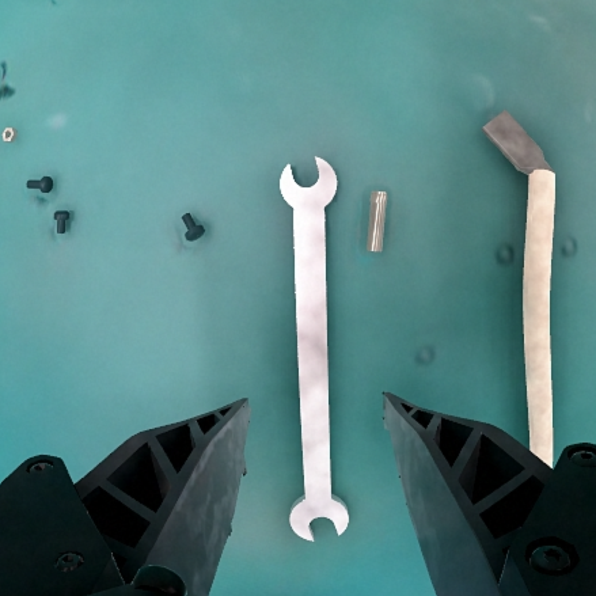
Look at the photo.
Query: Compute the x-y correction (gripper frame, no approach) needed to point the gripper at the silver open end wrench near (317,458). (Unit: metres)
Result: 0.001 m left and 0.027 m down
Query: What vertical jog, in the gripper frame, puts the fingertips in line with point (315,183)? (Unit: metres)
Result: 0.065 m up
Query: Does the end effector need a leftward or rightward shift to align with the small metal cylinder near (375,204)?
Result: right
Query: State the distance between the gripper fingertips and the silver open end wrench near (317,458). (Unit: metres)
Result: approximately 0.036 m
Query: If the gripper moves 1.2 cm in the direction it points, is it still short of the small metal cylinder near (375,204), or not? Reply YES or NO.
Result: YES
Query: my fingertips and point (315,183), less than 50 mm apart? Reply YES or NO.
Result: NO
